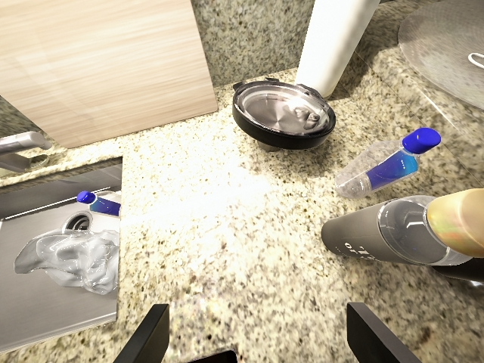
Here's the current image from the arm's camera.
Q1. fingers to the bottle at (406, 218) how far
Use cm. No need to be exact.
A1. About 16 centimetres

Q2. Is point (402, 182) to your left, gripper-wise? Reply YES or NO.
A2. NO

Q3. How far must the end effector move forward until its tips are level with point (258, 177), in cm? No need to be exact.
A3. About 30 centimetres

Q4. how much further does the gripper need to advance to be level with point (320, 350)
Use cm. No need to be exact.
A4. About 17 centimetres

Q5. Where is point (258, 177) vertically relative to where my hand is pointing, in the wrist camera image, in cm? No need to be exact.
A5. 8 centimetres up

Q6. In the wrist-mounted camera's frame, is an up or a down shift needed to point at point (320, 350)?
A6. Down

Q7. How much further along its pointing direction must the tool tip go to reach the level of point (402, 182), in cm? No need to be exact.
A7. About 27 centimetres

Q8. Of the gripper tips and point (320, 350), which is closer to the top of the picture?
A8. The gripper tips

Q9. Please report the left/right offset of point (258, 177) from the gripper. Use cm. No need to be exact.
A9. 3 centimetres to the right

